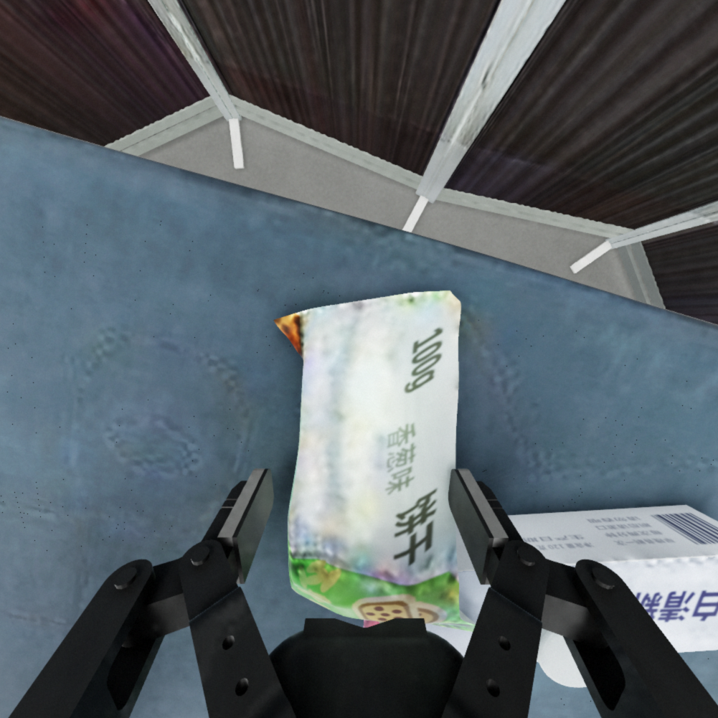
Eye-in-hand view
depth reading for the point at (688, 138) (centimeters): 45.8
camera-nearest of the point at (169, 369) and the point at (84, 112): point at (169, 369)
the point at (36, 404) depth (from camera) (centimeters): 16.8
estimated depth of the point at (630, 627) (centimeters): 6.8
